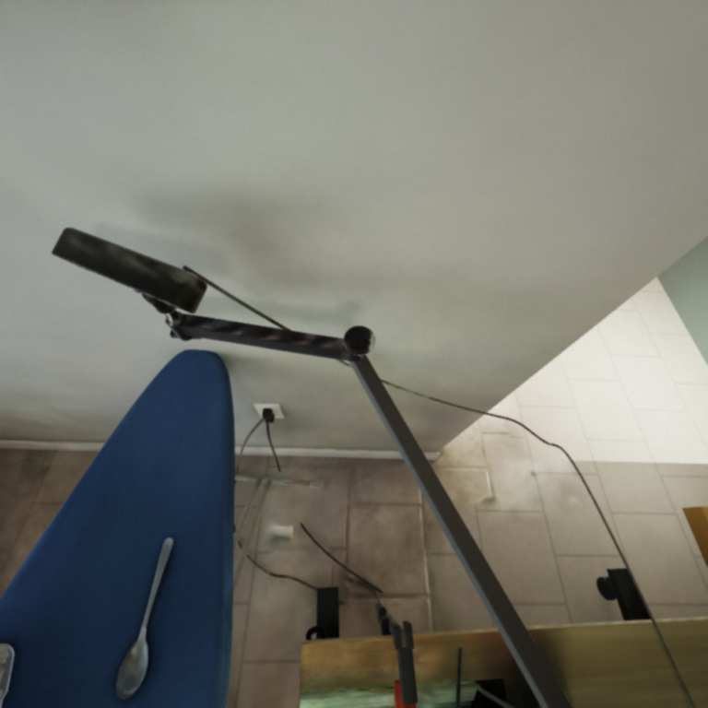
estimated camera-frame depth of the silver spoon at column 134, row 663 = 0.44 meters
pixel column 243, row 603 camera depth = 1.20 meters
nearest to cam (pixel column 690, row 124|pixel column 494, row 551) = pixel column 690, row 124
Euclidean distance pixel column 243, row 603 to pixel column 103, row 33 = 1.50 meters
